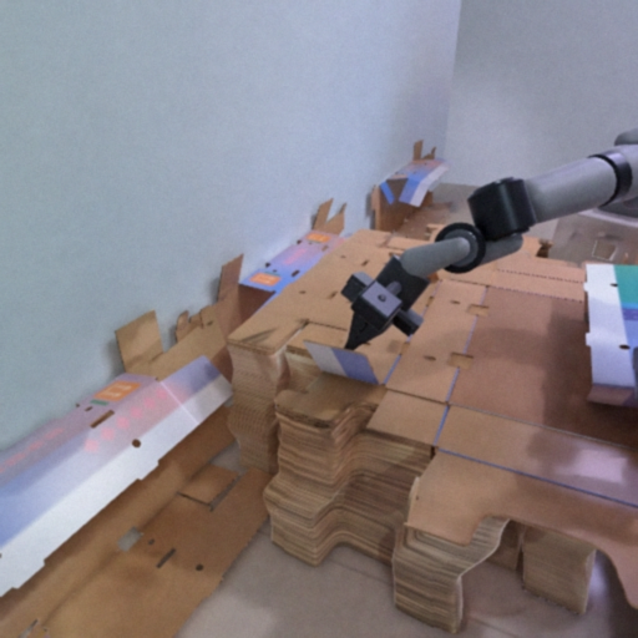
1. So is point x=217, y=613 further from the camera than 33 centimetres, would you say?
Yes.
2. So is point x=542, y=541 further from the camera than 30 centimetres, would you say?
Yes.
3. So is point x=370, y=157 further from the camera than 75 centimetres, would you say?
Yes.
